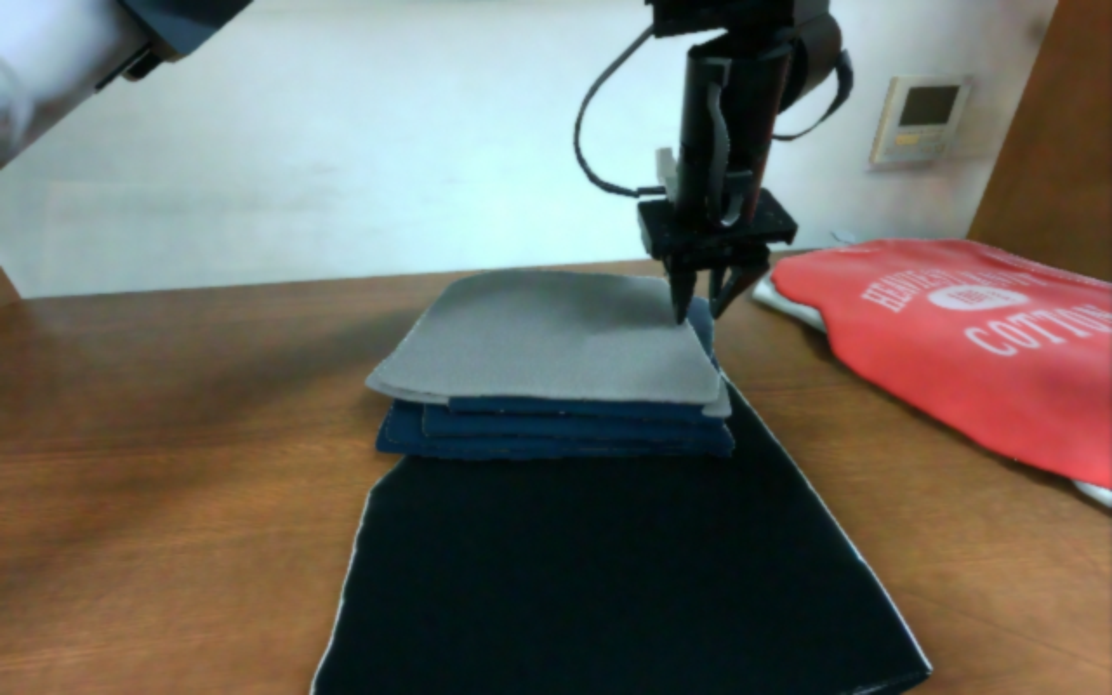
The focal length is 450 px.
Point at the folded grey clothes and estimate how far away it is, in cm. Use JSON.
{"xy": [487, 346], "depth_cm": 37.9}
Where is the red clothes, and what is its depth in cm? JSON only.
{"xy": [914, 341], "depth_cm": 43.6}
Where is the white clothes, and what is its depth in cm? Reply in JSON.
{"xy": [763, 294], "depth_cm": 57.8}
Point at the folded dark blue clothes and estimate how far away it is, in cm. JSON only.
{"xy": [555, 424], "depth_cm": 32.2}
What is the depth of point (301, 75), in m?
0.608
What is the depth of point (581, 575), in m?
0.252
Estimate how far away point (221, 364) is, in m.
0.504
